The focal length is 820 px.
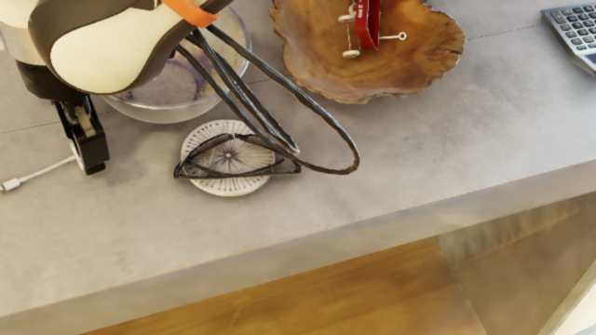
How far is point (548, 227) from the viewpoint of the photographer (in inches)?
54.41

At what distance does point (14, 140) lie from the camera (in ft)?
2.961

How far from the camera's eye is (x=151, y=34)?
57.1 centimetres

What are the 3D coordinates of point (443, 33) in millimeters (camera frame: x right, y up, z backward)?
(181, 166, -1022)

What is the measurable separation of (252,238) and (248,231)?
10 millimetres

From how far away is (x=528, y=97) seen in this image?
1.032 meters

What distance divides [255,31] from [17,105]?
0.306 meters

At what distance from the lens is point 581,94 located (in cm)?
104.6

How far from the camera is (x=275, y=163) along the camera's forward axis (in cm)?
89.9

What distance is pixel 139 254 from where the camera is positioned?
0.836 m

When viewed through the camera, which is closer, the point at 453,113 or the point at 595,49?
the point at 453,113

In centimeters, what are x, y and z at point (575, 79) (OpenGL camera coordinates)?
(35.9, 11.4, -106.1)

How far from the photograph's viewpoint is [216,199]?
0.886 metres

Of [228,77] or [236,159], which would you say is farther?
[236,159]

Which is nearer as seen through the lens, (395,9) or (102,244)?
(102,244)

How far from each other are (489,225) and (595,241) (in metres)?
0.312

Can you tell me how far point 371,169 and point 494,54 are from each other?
0.875ft

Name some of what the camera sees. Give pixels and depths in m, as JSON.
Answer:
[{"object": "red toy wagon", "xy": [358, 10], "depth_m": 1.002}, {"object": "black sunglasses", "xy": [209, 144], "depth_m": 0.903}, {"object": "white dongle", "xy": [6, 184], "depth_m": 0.857}]
